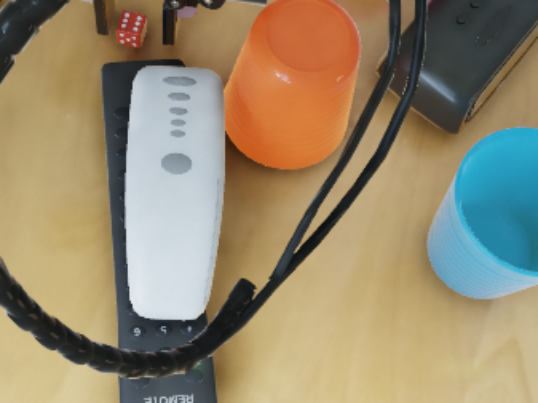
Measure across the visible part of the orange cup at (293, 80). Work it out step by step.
Real size: about 6.6 cm
Edge pixels: (233, 68), (352, 92)
Apparent size = sqrt((352 - 233)^2 + (92 - 68)^2) = 121 px
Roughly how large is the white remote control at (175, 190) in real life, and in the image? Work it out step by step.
Real size: about 13.4 cm
Edge pixels: (175, 67), (175, 319)
Apparent size = 319 - 67 = 252 px
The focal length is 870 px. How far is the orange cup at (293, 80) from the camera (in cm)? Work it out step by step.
Distance = focal length * real size / apparent size = 870 * 6.6 / 121 = 47.5 cm
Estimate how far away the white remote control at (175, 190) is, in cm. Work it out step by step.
Distance = focal length * real size / apparent size = 870 * 13.4 / 252 = 46.3 cm
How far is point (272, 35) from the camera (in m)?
0.442
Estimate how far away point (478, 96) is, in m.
0.493
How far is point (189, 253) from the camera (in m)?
0.430
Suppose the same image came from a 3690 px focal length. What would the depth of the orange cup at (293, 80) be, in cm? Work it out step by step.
Distance = focal length * real size / apparent size = 3690 * 6.6 / 121 = 201.3 cm
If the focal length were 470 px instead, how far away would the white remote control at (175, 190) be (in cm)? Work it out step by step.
Distance = focal length * real size / apparent size = 470 * 13.4 / 252 = 25.0 cm
